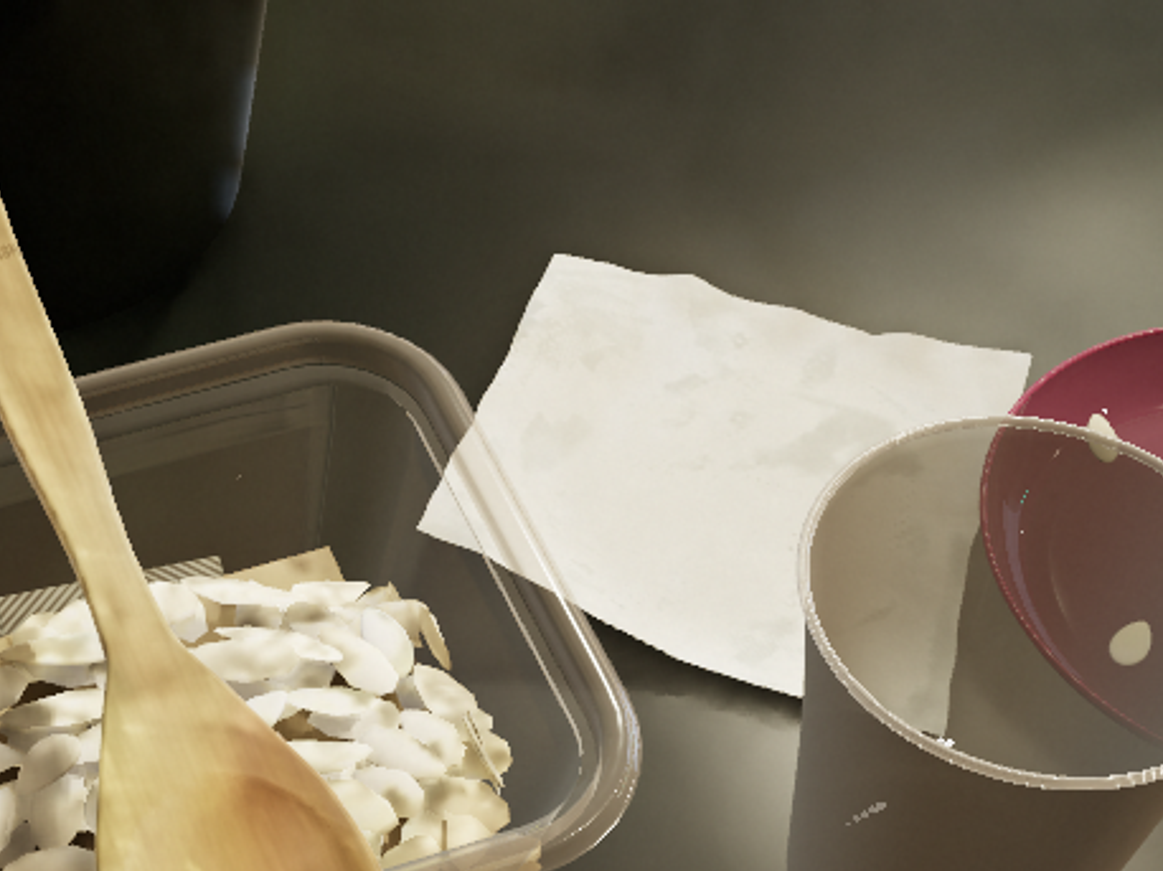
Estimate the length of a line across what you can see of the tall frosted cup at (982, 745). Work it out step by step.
Actual size ~ 9.4 cm
Edge pixels: (797, 589), (1124, 864)
Size in the image = sqrt((1124 - 797)**2 + (864 - 589)**2) = 427 px
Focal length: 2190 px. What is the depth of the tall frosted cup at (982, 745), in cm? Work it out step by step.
Distance = focal length * actual size / size in the image = 2190 * 9.4 / 427 = 48.2 cm
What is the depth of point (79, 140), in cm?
67.7
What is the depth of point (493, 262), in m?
0.774
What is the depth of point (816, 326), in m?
0.744
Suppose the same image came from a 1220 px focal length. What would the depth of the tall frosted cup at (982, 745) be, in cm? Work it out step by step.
Distance = focal length * actual size / size in the image = 1220 * 9.4 / 427 = 26.9 cm
